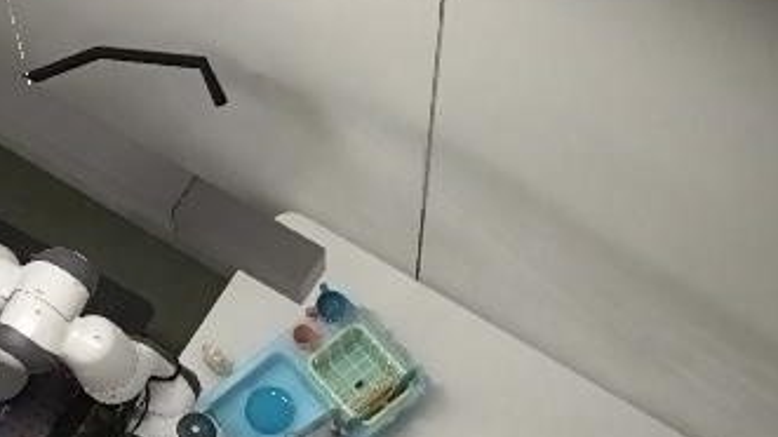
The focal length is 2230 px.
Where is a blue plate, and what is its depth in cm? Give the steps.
Location: (278, 412)
Opposite edges: (245, 409), (296, 409)
Size in pixels = 296 − 245 = 51 px
True size ≈ 9.9 cm
Distance = focal length × true size ÷ size in pixels = 2230 × 9.9 ÷ 51 = 432.9 cm
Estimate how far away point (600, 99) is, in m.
3.31
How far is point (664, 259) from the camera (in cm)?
366.7
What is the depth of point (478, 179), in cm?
382.6
